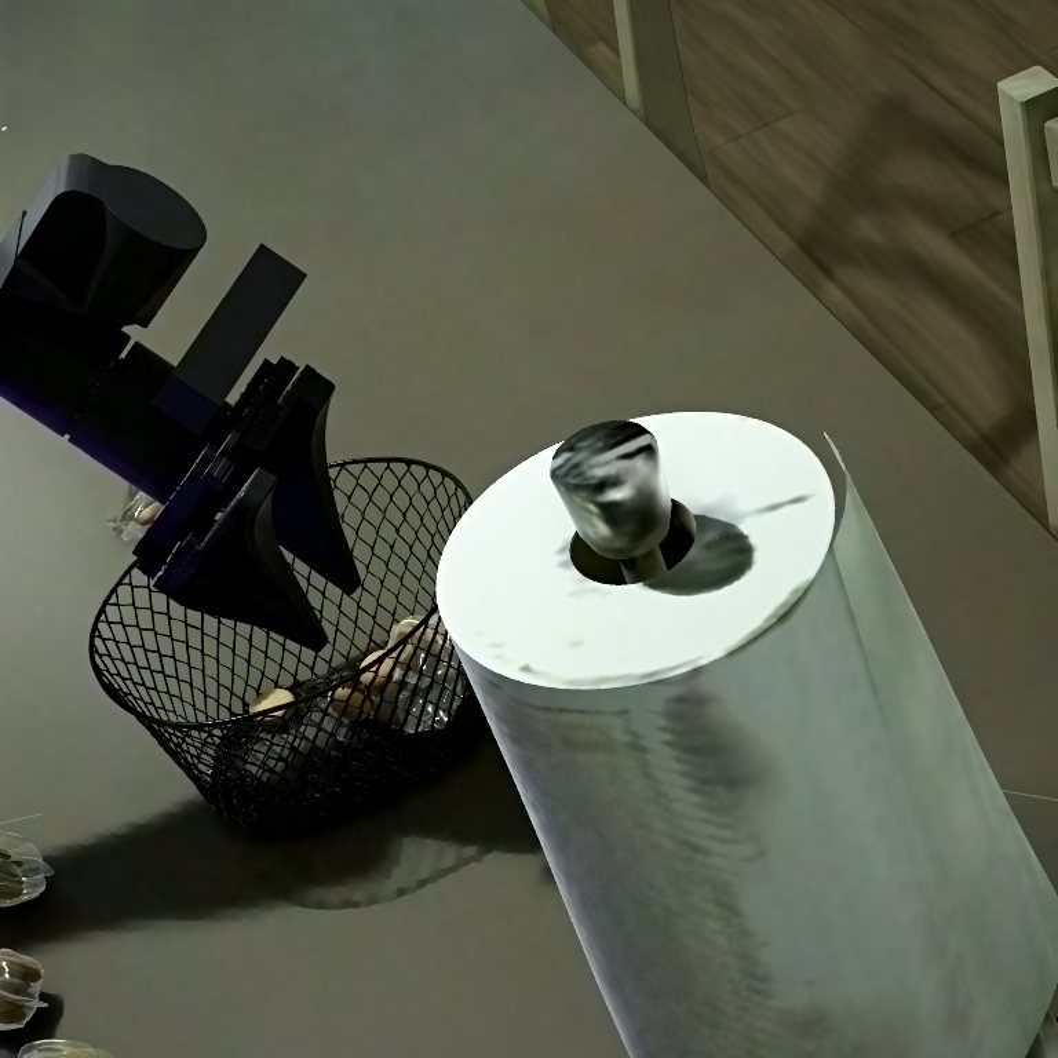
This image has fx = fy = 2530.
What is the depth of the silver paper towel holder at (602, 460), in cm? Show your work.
True size ≈ 3.3 cm
Edge pixels: (574, 525), (666, 479)
Size in the image = √((666 - 574)² + (525 - 479)²) = 103 px
Depth = focal length × true size / size in the image = 2530 × 3.3 / 103 = 81.1 cm
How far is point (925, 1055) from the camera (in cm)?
90.1
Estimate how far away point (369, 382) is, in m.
1.552
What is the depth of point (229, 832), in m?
1.260
